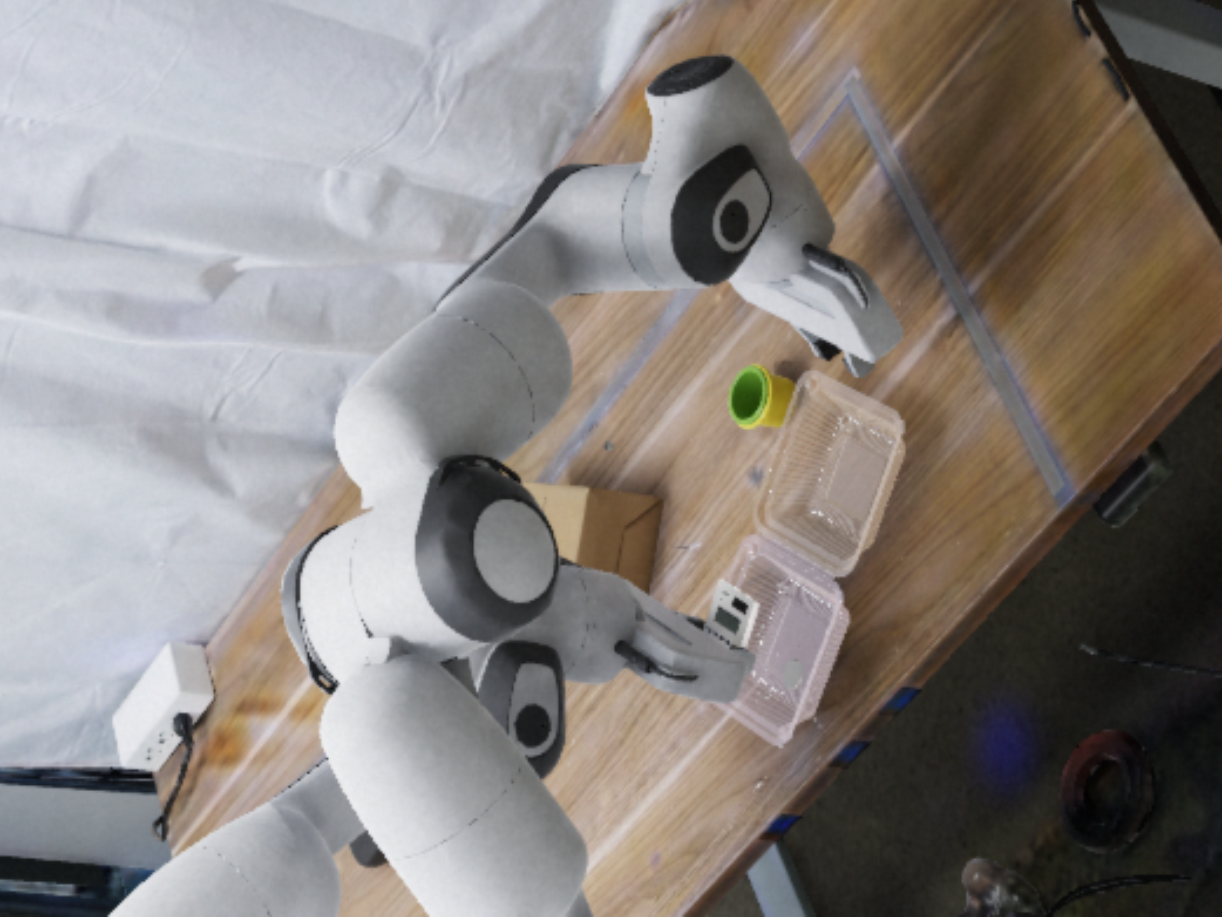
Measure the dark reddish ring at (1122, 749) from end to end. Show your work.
Physical size ~ 13.7 cm
Endpoints: (1105, 729), (1105, 853)
Size in the image = 853 - 729 = 124 px
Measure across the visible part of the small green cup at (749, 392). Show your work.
Physical size ~ 5.0 cm
Endpoints: (749, 366), (749, 423)
Size in the image = 423 - 366 = 57 px
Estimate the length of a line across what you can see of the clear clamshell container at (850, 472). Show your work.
Physical size ~ 28.8 cm
Endpoints: (743, 724), (861, 394)
Size in the image = sqrt((861 - 743)**2 + (724 - 394)**2) = 350 px
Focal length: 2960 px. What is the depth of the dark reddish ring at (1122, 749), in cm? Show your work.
Distance from the camera = focal length * physical size / size in the image = 2960 * 13.7 / 124 = 327.0 cm
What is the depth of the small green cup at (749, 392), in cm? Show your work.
Distance from the camera = focal length * physical size / size in the image = 2960 * 5.0 / 57 = 259.6 cm
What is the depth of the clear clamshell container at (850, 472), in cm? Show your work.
Distance from the camera = focal length * physical size / size in the image = 2960 * 28.8 / 350 = 243.6 cm
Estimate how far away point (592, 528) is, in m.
2.57
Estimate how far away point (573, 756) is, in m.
2.66
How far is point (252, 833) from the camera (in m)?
2.08
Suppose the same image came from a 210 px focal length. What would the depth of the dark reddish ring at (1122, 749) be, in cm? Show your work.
Distance from the camera = focal length * physical size / size in the image = 210 * 13.7 / 124 = 23.2 cm
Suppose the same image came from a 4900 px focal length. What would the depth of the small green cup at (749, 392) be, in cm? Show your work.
Distance from the camera = focal length * physical size / size in the image = 4900 * 5.0 / 57 = 429.8 cm
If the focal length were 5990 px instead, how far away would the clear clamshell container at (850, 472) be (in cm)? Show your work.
Distance from the camera = focal length * physical size / size in the image = 5990 * 28.8 / 350 = 492.9 cm
